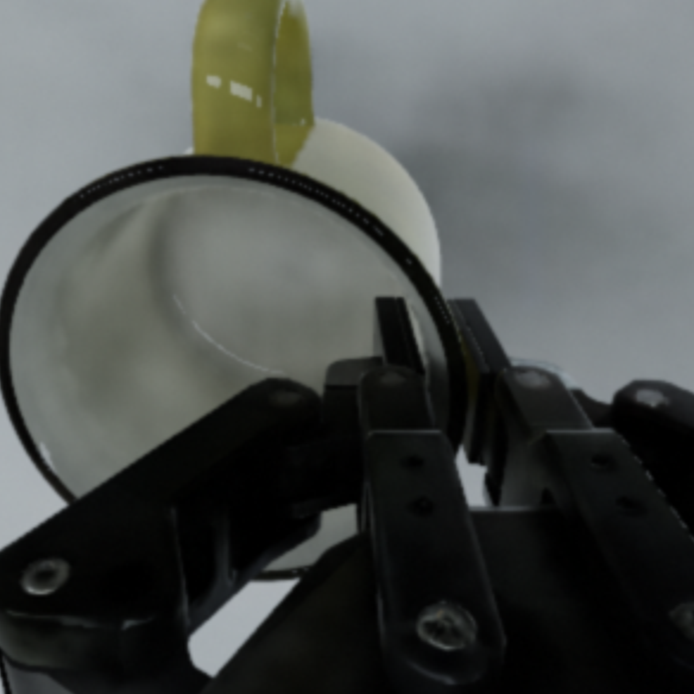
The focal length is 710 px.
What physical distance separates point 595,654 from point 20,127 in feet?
0.846

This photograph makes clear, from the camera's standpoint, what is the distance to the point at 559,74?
0.766 feet

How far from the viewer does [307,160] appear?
0.152m

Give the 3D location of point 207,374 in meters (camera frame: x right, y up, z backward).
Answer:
(-0.044, -0.008, -0.220)

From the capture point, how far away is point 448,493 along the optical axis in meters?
0.090

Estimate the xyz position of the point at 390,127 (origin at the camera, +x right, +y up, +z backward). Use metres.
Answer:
(0.015, 0.077, -0.245)

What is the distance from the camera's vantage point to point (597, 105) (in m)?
0.237

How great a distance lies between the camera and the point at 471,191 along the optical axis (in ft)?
0.829

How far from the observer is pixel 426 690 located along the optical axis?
68 mm

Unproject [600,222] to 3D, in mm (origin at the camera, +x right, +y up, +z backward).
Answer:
(89, 45, -254)

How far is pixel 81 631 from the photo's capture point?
0.077 meters

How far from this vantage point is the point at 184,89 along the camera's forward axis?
0.804ft

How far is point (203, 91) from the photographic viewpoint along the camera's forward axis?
0.128m
